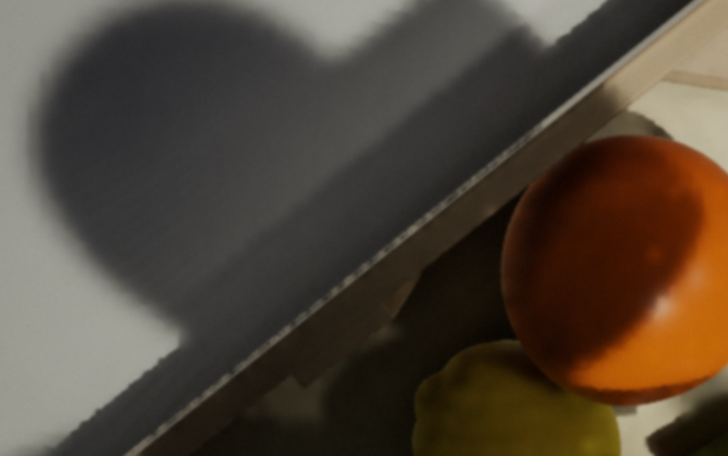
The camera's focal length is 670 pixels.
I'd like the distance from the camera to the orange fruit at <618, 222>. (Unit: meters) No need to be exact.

0.14 m or so.

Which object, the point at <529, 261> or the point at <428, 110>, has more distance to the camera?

I'd go with the point at <428, 110>.

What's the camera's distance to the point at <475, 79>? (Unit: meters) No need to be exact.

Looks like 0.21 m.

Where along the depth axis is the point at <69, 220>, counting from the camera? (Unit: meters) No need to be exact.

The point at <69, 220> sits about 0.26 m away.

